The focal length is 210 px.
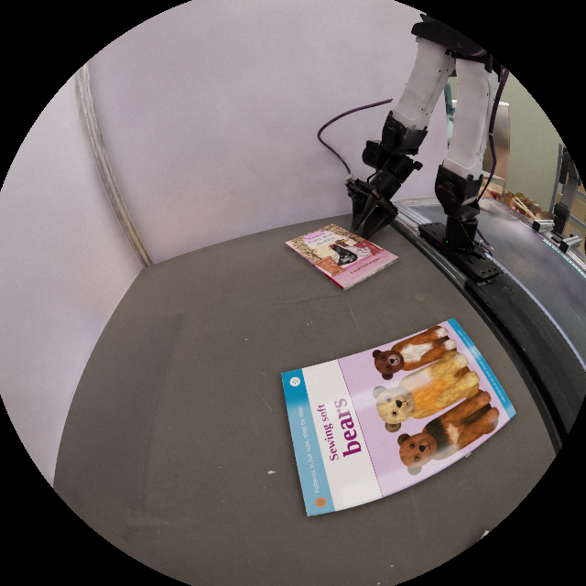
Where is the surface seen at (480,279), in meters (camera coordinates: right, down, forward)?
(0.297, -0.021, 0.247)

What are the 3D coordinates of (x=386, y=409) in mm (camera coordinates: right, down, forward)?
(88, 110, 167)

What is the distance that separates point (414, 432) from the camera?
0.142m

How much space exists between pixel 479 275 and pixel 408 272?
125mm

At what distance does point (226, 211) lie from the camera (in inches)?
21.52

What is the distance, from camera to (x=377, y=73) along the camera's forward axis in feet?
1.045

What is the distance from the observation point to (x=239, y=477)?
0.468ft

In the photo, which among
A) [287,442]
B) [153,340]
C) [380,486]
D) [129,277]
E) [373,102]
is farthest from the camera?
[129,277]

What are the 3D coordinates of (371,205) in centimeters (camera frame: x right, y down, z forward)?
(14.7, -16.4, 36.0)

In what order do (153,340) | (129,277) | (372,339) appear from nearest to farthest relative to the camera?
(372,339) < (153,340) < (129,277)

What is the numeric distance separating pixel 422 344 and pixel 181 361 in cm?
31.1

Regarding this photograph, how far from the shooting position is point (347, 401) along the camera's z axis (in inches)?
7.21

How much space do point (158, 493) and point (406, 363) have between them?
30.7cm

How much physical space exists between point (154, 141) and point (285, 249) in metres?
0.470

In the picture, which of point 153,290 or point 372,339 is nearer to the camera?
point 372,339

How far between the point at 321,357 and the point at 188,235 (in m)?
0.544

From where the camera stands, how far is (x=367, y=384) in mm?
192

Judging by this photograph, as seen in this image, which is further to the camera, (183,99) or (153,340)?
(183,99)

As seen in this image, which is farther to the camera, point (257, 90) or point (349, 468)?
point (257, 90)

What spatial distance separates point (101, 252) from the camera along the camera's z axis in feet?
1.306

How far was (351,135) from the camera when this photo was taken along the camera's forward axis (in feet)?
1.457

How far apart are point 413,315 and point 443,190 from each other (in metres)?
0.212

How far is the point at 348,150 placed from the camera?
18.61 inches
